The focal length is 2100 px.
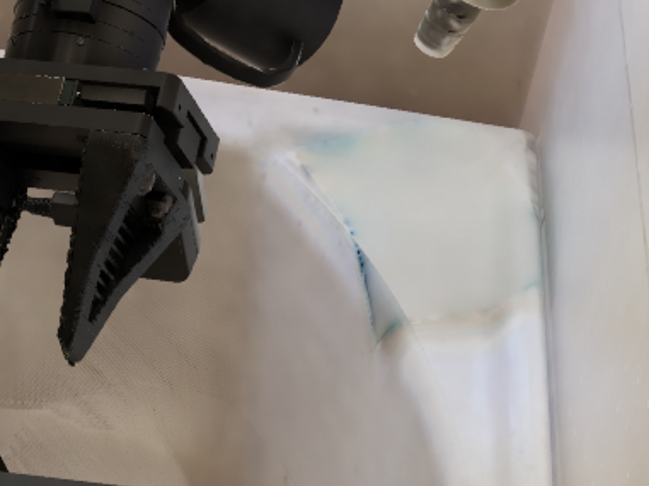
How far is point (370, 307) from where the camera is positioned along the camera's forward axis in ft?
2.938

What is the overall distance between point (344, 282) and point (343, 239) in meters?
0.019

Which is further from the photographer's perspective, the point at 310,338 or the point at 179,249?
the point at 310,338

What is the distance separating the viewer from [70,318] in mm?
738

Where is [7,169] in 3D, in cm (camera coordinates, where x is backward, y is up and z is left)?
(-79.1, 2.8, 12.0)

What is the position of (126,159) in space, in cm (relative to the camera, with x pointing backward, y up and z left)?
(-73.2, 2.9, 6.9)

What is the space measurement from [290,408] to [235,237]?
0.272ft

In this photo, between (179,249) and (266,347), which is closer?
(179,249)

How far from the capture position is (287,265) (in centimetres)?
94.9

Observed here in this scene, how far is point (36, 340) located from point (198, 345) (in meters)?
0.077

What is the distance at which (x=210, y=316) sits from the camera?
3.241 ft

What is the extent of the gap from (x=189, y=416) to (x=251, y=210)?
0.122 m

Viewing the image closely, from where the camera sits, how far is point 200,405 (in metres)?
1.015

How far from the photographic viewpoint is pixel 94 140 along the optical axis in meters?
0.736

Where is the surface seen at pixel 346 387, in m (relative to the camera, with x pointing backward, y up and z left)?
(-0.923, -0.064, -0.010)

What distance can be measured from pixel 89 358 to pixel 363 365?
16.1 cm

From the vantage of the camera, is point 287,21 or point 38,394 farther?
point 38,394

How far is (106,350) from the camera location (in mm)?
999

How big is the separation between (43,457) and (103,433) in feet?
0.112

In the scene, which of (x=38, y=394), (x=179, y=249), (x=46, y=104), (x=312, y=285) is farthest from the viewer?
(x=38, y=394)

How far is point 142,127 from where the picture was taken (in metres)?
0.735

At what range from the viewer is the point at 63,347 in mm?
738

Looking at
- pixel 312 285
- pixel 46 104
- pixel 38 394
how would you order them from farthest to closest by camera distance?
pixel 38 394 → pixel 312 285 → pixel 46 104
